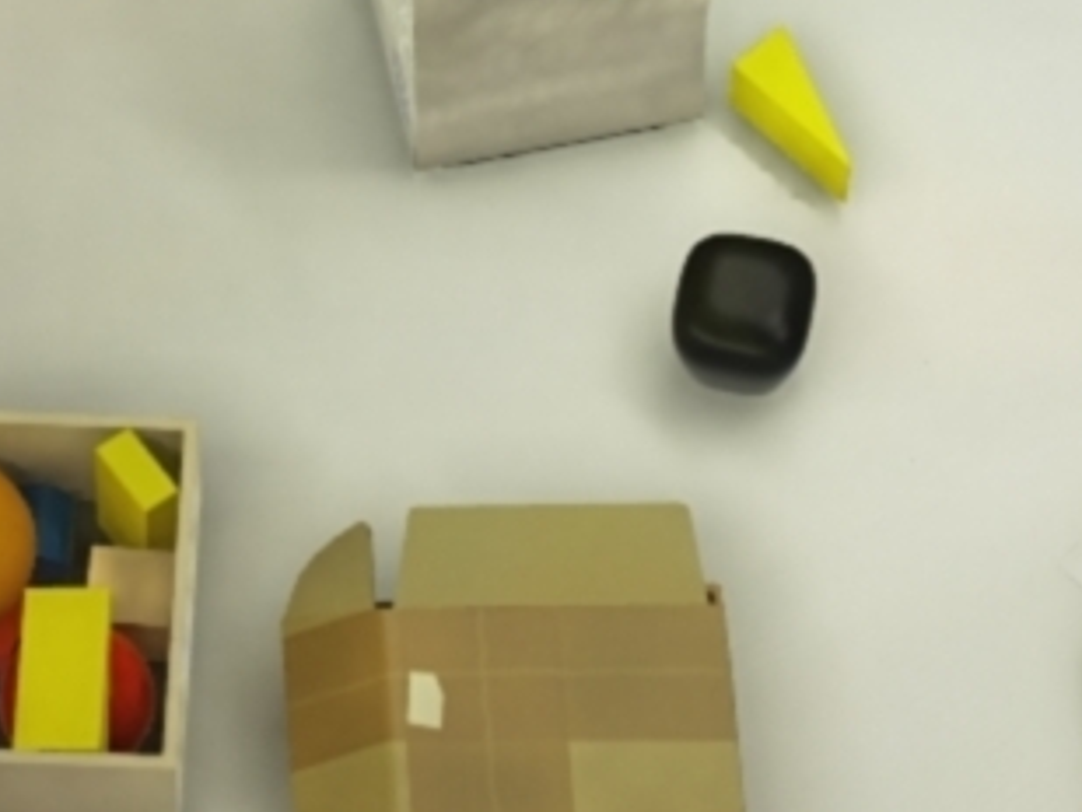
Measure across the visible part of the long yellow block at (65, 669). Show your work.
True size ≈ 3.1 cm
Endpoints: (17, 668), (107, 671)
Size in the image = √((107 − 17)² + (671 − 668)²) = 90 px
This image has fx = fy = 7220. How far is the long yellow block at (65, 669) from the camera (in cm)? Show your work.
Distance from the camera = focal length × true size / size in the image = 7220 × 3.1 / 90 = 248.7 cm
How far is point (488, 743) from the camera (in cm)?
244.7
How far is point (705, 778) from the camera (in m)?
2.455
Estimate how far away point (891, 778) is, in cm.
251.3
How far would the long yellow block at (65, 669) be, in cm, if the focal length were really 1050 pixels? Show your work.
Distance from the camera = focal length × true size / size in the image = 1050 × 3.1 / 90 = 36.2 cm
